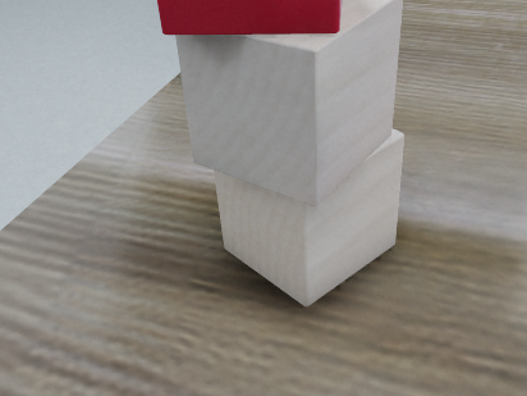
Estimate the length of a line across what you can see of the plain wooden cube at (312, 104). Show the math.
True size ~ 4.0 cm
Endpoints: (188, 123), (394, 93)
Size in the image = sqrt((394 - 188)**2 + (123 - 93)**2) = 208 px
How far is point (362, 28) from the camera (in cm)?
10.4
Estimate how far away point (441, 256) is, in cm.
14.7
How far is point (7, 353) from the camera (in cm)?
13.4
